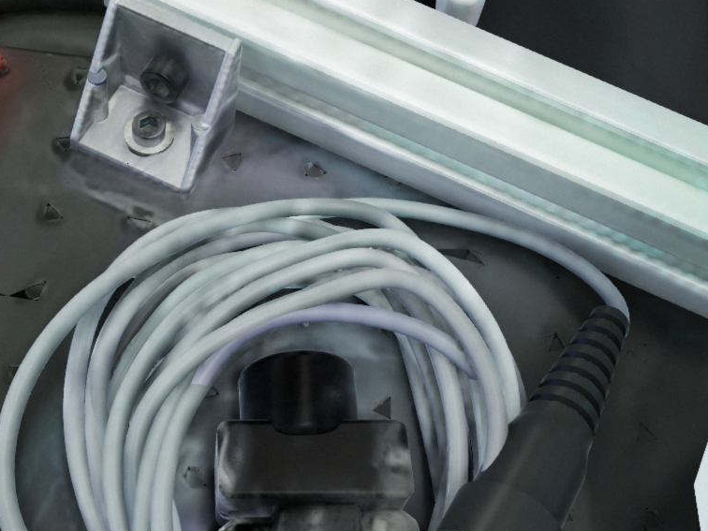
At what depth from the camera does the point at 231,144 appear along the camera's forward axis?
0.351 m

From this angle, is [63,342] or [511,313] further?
[511,313]

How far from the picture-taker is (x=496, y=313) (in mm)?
336

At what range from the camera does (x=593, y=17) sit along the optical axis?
40.6 cm

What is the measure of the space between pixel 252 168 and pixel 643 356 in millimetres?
132

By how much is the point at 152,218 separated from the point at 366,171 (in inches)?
2.69

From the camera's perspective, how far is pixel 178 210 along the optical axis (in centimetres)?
33.8

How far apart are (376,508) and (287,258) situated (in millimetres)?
73

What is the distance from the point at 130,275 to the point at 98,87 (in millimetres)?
62

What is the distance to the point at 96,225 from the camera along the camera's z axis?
0.332 metres

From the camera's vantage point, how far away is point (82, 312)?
0.294m

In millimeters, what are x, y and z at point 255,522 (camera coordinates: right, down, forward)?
(-24, 62, 271)

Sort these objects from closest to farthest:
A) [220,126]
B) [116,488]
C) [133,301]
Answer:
1. [116,488]
2. [133,301]
3. [220,126]

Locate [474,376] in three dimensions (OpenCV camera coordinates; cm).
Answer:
(3.1, 2.9, 29.2)

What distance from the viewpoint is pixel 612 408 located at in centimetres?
32.7

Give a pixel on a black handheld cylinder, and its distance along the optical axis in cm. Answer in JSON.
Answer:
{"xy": [491, 502], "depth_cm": 25.8}

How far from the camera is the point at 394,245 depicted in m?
0.311

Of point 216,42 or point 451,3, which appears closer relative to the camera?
point 216,42

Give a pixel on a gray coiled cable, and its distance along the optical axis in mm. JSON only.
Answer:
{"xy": [450, 375], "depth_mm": 295}
